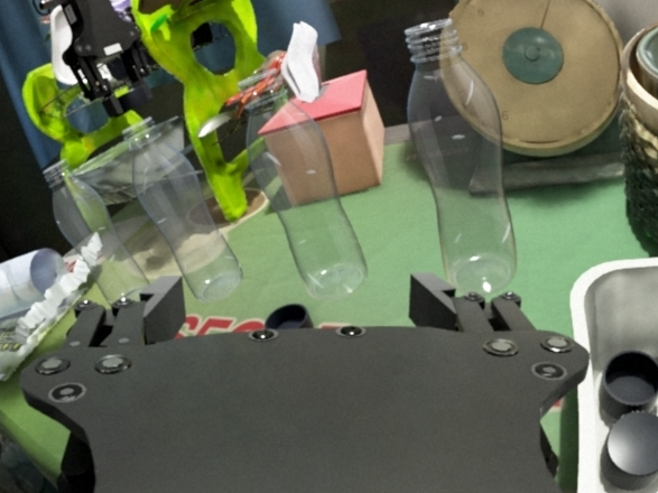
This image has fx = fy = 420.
Quick one: the tissue @ 296,67 nearer the lens than the spot at 611,193? Reply YES or NO.
=> NO
Given the spot at 147,113 and the clear plastic bottle @ 173,192, return the one closer to the camera.
=> the clear plastic bottle @ 173,192
How far do you reckon the clear plastic bottle @ 173,192 is from the tissue @ 296,67? Write numbers in words.
=> three hundred twenty-one millimetres
